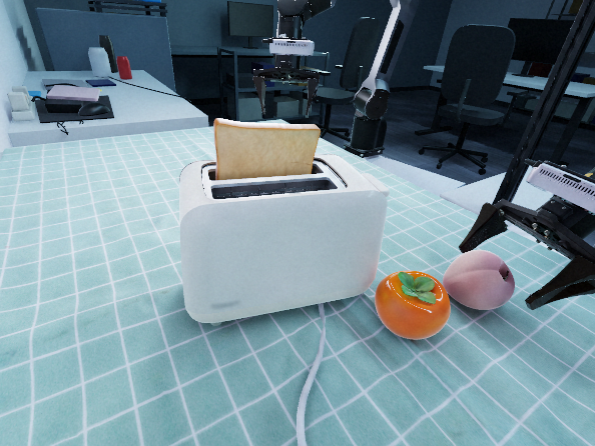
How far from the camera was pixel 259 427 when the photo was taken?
28.4cm

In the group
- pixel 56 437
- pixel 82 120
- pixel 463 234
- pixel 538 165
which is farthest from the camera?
pixel 82 120

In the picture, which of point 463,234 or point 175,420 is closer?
point 175,420

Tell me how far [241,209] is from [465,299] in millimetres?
306

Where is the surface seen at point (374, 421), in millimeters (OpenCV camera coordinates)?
(70, 182, 294)

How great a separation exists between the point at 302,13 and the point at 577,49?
547mm

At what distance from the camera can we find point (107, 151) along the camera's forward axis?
2.588 feet

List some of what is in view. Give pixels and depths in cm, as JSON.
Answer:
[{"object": "bread slice", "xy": [249, 140], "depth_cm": 32.5}, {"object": "white power cord", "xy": [306, 389], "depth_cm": 28.6}, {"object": "orange persimmon", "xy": [422, 307], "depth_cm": 34.1}, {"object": "pink peach", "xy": [494, 281], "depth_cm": 37.9}]

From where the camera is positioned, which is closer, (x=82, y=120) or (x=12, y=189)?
(x=12, y=189)

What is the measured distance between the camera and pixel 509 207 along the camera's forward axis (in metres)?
0.438

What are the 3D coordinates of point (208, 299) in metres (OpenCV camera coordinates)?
(-0.090, 0.078, 0.324)

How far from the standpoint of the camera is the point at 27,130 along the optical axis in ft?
3.096

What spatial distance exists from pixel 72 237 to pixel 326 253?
409 millimetres

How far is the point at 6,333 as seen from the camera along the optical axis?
333 mm

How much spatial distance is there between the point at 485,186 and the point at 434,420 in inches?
33.62

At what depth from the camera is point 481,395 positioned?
1.056 feet

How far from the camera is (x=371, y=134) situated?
0.869 metres

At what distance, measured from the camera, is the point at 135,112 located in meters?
1.183
